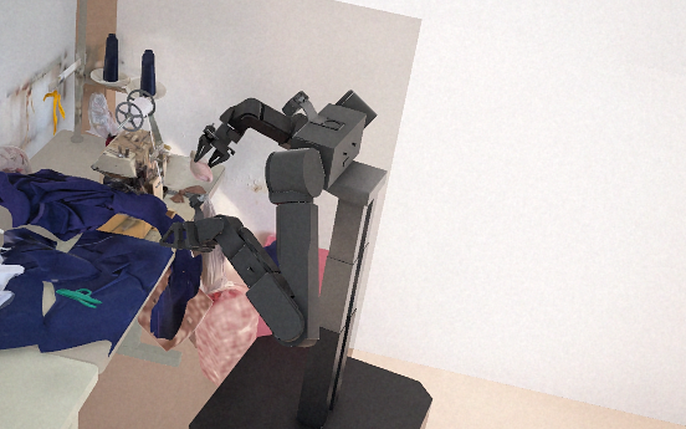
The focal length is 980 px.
Operator: Using depth, how far is the navy blue fabric at 64,212 from the thread stand at 80,61? Answer in metres. Roughly is fine.
Robot: Best guess: 0.6 m.
Operator: Is the camera more than 2 m away from the overlock machine at 127,162?
Robot: Yes
Operator: Order the spot at pixel 349,249 and the thread stand at 80,61 by distance to the camera: which is closest?
Robot: Looks like the spot at pixel 349,249.
Operator: Let me know the depth of the navy thread cone at 149,60. Answer in metres. Roughly is fine.
Robot: Close to 3.0 m.
Operator: depth of the navy blue fabric at 64,212
Answer in metres. Roughly is fine.
Robot: Roughly 2.6 m from the viewpoint.
Operator: depth of the spot at pixel 321,381
Answer in metres. Roughly is fine.
Robot: 2.8 m.
